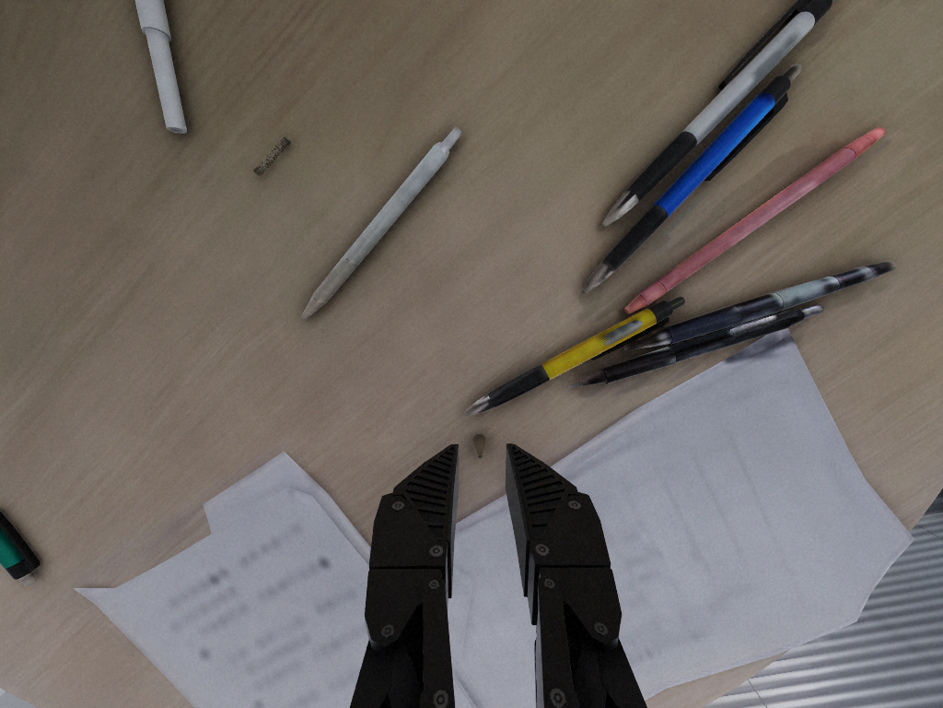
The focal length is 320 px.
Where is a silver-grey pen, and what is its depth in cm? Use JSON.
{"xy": [702, 127], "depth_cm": 16.6}
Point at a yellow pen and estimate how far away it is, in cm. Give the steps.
Pixel: (558, 366)
Edges: (465, 416), (685, 301)
Size in pixels = √((685 - 465)² + (416 - 301)²) = 248 px
Actual size ≈ 14.6 cm
Distance from the camera = focal length · actual size / size in pixels = 320 · 14.6 / 248 = 18.8 cm
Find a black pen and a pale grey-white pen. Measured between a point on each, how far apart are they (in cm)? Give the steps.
Black pen: at (731, 336), depth ≈ 19.2 cm
Pale grey-white pen: at (378, 225), depth ≈ 17.8 cm
Difference across the image ≈ 21.3 cm
Depth difference = 19.2 - 17.8 = 1.4 cm
Total distance = √(difference across the image² + depth difference²) = √(21.3² + 1.4²) = 21.3 cm
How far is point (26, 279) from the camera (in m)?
0.194
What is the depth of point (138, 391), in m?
0.210
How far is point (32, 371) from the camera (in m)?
0.207
